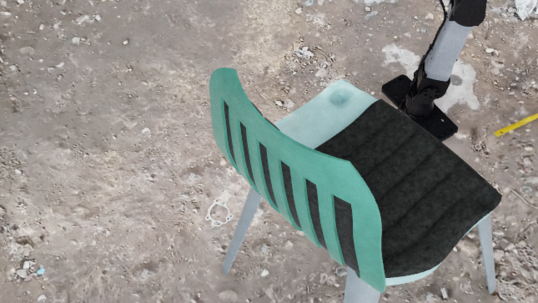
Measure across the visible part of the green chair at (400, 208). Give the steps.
Actual size: about 46.1 cm
Opposite edges: (246, 198), (490, 214)
Size in pixels = sqrt((490 - 246)^2 + (214 - 198)^2) = 245 px
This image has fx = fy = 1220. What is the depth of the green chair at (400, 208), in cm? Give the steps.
Depth = focal length * actual size / size in pixels = 1220 * 46.1 / 245 = 229.6 cm
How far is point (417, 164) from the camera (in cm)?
234.7
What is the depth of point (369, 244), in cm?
201.4
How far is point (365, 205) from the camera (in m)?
1.940
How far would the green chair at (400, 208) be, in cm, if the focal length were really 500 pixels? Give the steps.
Depth = focal length * actual size / size in pixels = 500 * 46.1 / 245 = 94.1 cm
